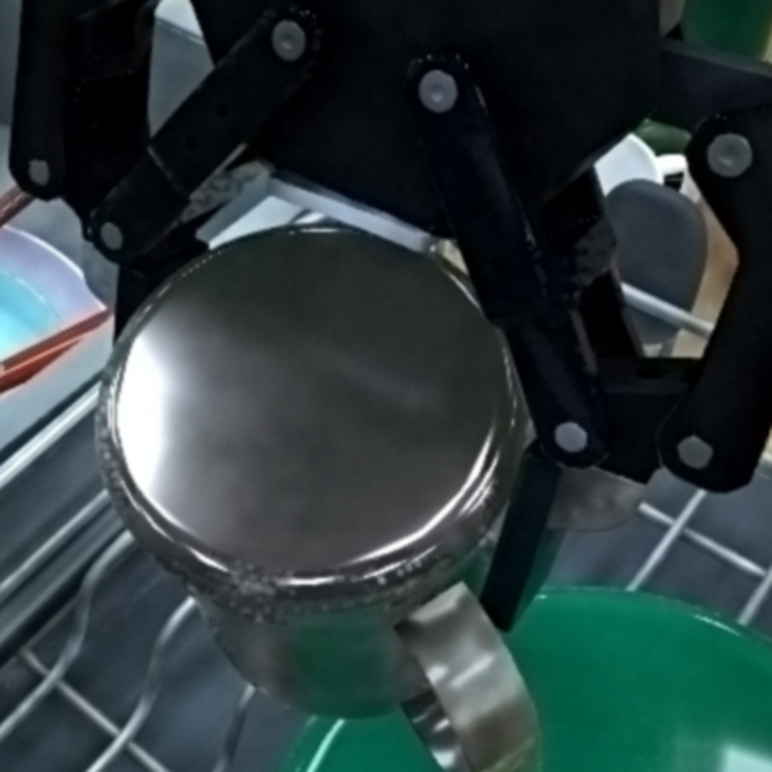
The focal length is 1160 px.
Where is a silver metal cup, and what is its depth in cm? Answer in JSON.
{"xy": [325, 515], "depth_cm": 18.9}
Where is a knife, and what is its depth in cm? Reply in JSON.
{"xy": [9, 376], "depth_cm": 46.8}
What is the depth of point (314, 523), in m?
0.19
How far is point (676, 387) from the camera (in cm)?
17.7
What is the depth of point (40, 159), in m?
0.22
